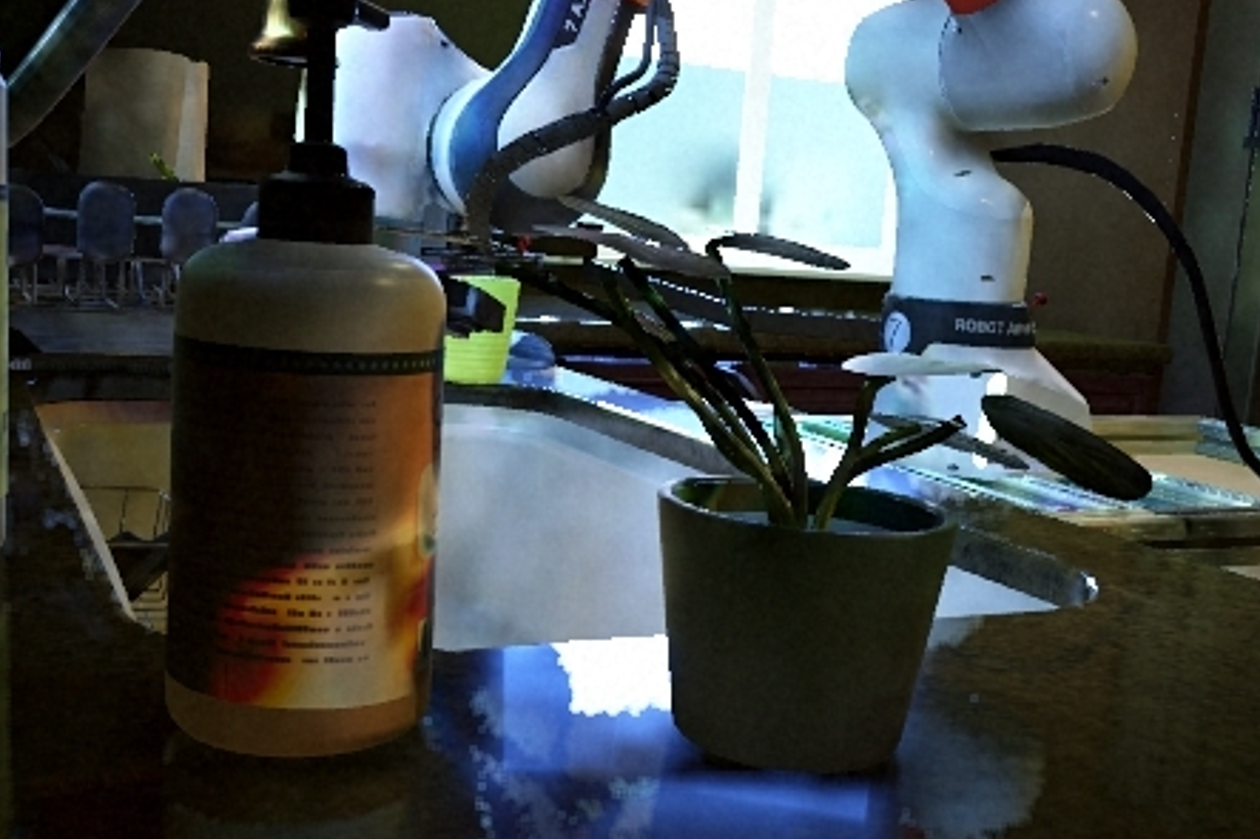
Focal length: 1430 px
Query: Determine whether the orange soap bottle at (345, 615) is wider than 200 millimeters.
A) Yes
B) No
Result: B
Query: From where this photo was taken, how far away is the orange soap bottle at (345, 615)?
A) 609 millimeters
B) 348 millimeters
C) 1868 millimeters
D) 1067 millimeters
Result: B
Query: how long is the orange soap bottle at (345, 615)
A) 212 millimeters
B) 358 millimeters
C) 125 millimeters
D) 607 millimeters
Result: C
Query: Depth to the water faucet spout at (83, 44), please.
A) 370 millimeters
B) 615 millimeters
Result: B
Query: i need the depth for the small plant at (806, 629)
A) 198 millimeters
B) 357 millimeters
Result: B
